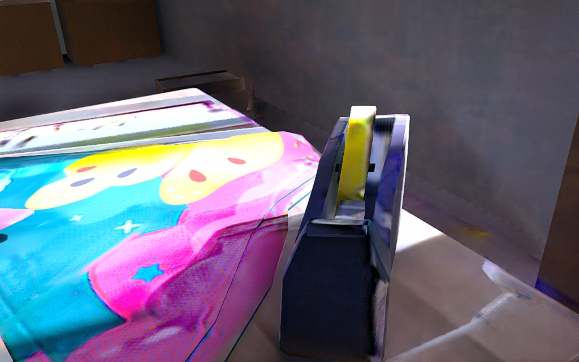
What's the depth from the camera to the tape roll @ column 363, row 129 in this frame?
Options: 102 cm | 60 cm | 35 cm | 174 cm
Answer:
35 cm
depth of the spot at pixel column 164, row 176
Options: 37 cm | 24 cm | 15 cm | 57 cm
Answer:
57 cm
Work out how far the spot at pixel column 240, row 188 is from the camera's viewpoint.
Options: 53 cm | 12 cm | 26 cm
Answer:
53 cm
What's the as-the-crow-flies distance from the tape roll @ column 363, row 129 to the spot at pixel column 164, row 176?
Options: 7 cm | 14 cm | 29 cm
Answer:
29 cm
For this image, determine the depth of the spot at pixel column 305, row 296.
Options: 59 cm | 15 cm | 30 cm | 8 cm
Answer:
30 cm
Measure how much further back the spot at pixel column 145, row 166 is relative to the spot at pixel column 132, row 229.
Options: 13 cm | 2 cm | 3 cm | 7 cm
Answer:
13 cm
